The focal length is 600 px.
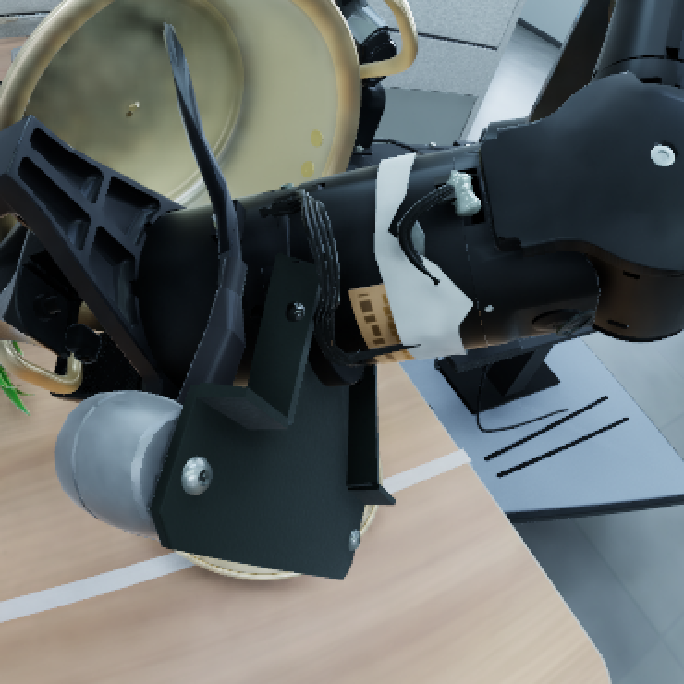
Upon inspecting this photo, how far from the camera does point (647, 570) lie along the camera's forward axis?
1279 millimetres

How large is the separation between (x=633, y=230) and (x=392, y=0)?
140 millimetres

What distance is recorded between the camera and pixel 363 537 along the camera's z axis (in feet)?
1.183

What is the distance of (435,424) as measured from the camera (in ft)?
1.454

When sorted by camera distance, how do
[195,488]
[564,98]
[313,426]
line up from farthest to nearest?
[564,98]
[313,426]
[195,488]

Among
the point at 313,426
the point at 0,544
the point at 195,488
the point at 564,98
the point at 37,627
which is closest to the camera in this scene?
the point at 195,488

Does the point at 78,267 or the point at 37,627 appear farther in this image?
the point at 37,627

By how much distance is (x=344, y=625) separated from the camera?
0.315 metres

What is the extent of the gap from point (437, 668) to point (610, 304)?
0.256 m

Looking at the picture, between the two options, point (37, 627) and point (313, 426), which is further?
point (37, 627)

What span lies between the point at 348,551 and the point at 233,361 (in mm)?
91

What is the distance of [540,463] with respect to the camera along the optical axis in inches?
41.01

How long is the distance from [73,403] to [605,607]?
1258 mm

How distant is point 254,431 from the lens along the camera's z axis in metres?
0.128

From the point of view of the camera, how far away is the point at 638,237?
119 mm

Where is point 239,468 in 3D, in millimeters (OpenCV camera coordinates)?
(-22, 27, 123)

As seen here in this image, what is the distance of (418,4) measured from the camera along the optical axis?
1.095 metres

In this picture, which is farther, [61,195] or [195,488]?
[61,195]

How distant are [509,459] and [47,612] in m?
0.888

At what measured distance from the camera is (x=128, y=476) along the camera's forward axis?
3.87 inches

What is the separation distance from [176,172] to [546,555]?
1244 millimetres

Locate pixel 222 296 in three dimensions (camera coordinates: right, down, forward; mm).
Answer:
(-27, -10, 131)

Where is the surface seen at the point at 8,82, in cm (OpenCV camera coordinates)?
(-10.3, -8.0, 15.2)
